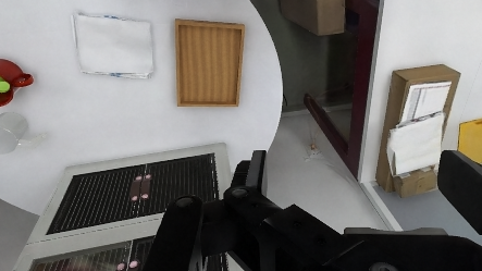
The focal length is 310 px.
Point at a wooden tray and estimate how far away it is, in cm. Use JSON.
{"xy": [205, 76], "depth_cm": 84.1}
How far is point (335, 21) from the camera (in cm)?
114.1
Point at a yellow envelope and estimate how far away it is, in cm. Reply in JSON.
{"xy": [480, 133], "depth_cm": 118.8}
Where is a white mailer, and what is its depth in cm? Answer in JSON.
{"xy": [409, 154], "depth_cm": 102.7}
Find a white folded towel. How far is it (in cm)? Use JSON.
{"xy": [110, 52], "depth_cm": 75.9}
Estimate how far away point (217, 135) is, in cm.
95.3
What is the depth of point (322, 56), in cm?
172.0
